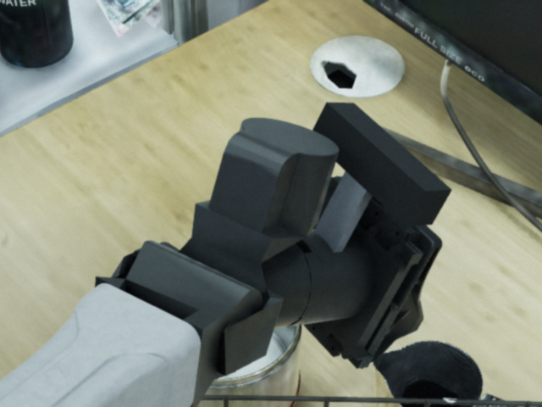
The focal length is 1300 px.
At what distance from the camera does the spot at (x=138, y=225) appear? Reply in plain English.
Answer: Approximately 44.1 in.
how far away is the spot at (x=306, y=295) from the camera in this shot
Reply in plain English.
Answer: About 29.7 in.
Tell me if the black wire rack at (x=365, y=400) is nearer to the camera than 70 in.
Answer: yes
Work out how far the spot at (x=44, y=45) is from the camera's viewpoint. Reply in plain English.
Answer: 52.0 in.
Tell me if the spot at (x=456, y=248) is nearer to the camera than 30 in.
Answer: no
